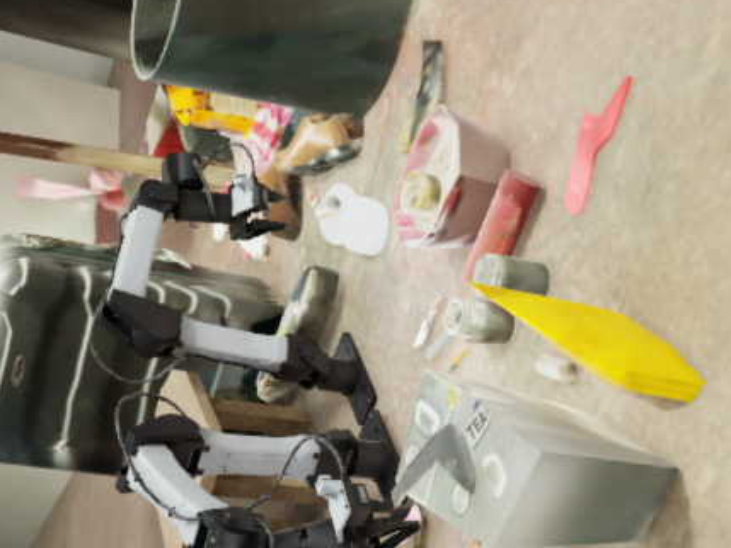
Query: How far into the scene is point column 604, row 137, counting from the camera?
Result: 1.44 meters
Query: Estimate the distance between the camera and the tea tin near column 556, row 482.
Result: 1.13 meters
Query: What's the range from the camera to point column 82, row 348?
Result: 2.11 meters
